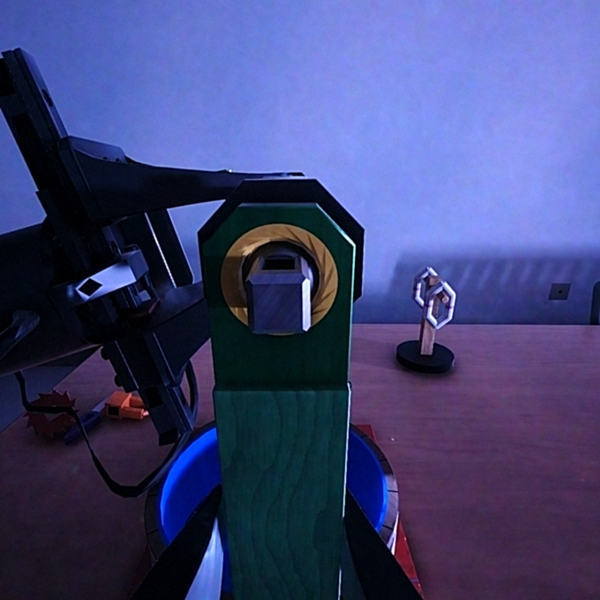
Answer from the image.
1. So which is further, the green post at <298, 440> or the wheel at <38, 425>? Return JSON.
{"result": "wheel"}
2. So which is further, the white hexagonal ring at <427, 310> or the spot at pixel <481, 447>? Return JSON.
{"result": "white hexagonal ring at <427, 310>"}
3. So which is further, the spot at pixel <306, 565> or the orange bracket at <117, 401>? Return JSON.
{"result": "orange bracket at <117, 401>"}
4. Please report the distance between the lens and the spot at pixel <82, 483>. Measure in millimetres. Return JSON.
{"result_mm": 254}
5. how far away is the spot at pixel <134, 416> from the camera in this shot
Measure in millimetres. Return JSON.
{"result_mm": 316}
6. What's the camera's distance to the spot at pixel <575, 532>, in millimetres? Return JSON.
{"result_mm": 217}
